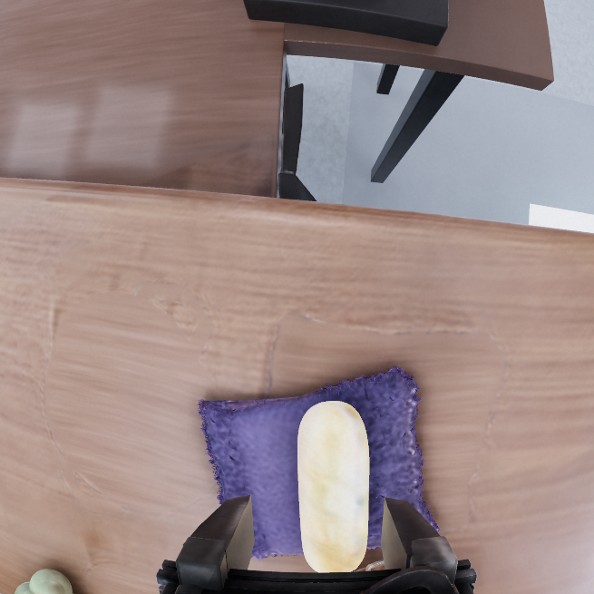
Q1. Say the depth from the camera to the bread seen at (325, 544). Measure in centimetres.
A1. Approx. 18.0 centimetres.

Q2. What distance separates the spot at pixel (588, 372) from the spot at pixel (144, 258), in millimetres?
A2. Approx. 258 millimetres.

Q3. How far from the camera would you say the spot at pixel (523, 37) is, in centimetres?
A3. Approx. 20.5 centimetres.

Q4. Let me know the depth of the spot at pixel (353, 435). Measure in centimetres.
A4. Approx. 17.7 centimetres.

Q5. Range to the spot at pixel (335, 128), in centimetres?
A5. Approx. 90.2 centimetres.

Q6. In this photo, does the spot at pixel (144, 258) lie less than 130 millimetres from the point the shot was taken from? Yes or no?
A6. No.

